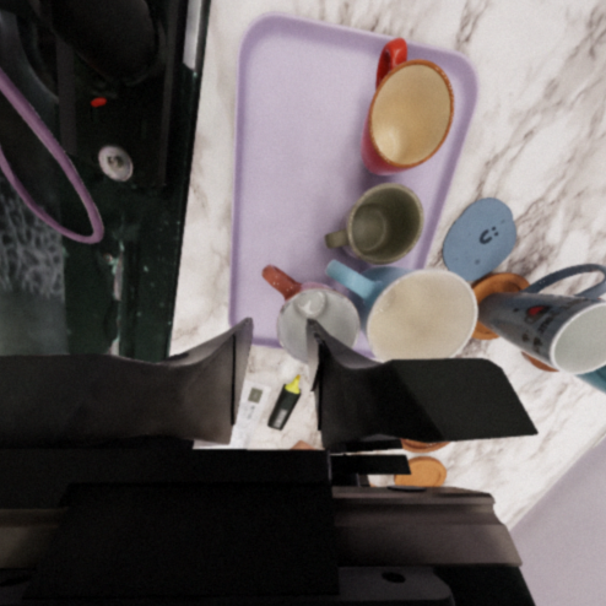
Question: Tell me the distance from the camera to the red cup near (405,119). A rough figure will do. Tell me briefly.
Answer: The camera is 18 centimetres from the red cup near (405,119).

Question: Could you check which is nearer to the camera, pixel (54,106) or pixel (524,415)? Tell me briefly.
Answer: Pixel (524,415) is nearer.

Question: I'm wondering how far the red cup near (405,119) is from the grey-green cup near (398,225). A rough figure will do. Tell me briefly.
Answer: About 9 centimetres apart.

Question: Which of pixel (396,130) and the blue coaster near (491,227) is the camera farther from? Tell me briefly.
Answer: I think the blue coaster near (491,227).

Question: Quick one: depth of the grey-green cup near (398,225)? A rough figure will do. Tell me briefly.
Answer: Estimated at 20 centimetres.

